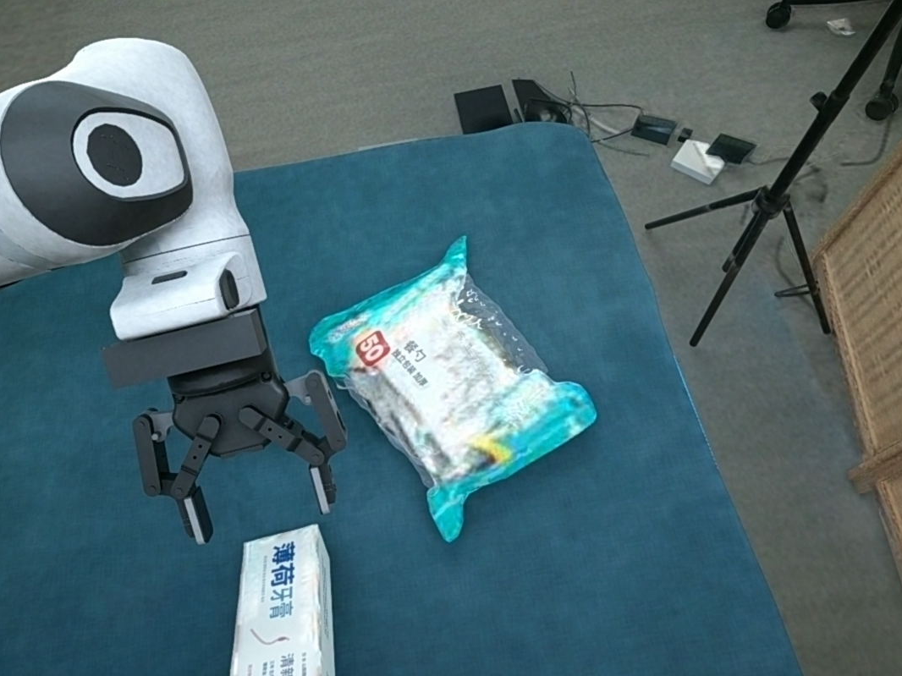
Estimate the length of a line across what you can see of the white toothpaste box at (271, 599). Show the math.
Real size: about 6.8 cm
Endpoints: (238, 599), (331, 599)
Size in the image = 331 - 238 = 93 px
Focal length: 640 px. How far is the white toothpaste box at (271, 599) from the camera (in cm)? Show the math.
Distance from the camera = focal length * real size / size in the image = 640 * 6.8 / 93 = 46.8 cm
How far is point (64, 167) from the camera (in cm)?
31.4
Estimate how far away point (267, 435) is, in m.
0.452
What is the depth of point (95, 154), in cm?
32.6
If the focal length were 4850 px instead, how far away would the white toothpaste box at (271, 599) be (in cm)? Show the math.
Distance from the camera = focal length * real size / size in the image = 4850 * 6.8 / 93 = 354.6 cm
